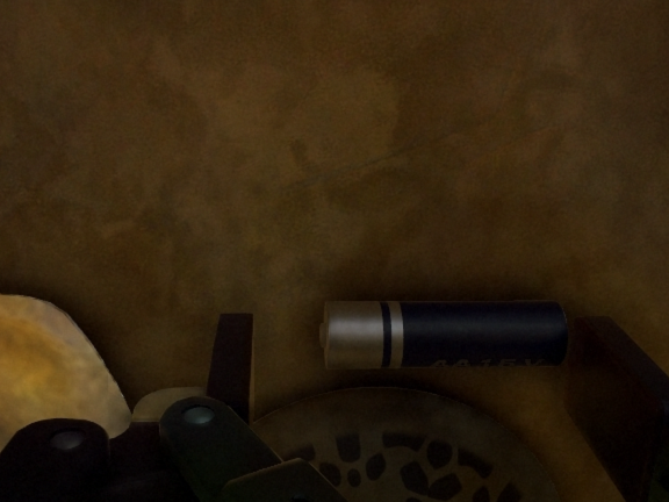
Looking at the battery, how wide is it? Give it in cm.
1.4

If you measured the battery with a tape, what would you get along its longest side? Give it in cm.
5.1

